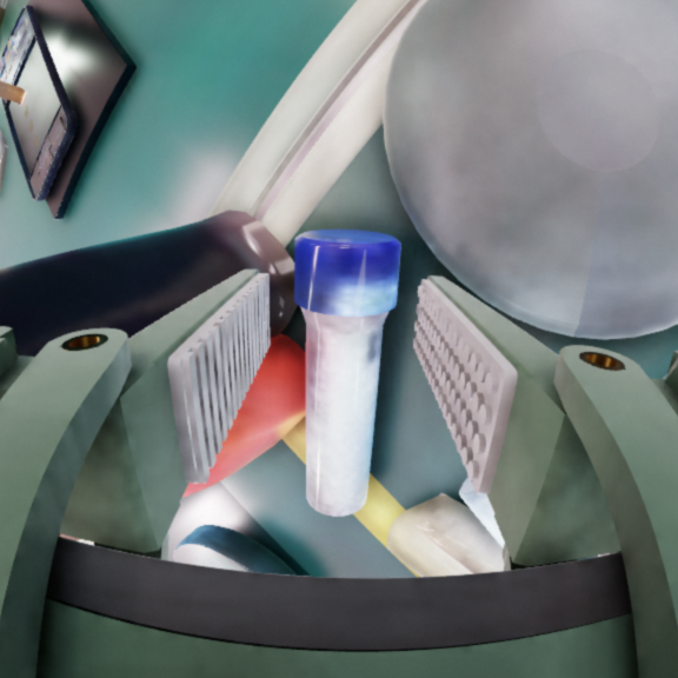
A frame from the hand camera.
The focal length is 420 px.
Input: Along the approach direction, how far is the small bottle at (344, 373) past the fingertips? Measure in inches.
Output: 0.4
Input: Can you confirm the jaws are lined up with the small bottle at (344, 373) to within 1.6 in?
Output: yes
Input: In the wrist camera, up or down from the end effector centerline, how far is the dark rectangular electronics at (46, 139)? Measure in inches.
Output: 3.5 up
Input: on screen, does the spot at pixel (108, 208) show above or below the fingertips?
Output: above
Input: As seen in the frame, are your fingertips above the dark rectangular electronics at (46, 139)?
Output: no
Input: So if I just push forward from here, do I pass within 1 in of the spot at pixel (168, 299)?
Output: no
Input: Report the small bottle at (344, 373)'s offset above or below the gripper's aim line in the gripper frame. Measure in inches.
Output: 0.9 down
